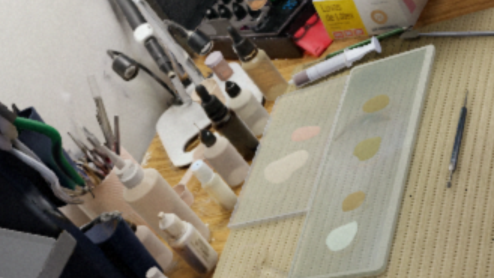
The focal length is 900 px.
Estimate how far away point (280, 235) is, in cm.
86.5
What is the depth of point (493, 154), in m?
0.768
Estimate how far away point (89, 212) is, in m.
0.977
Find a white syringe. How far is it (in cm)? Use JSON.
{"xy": [341, 59], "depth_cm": 98.1}
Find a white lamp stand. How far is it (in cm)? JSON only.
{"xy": [149, 32], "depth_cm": 105.2}
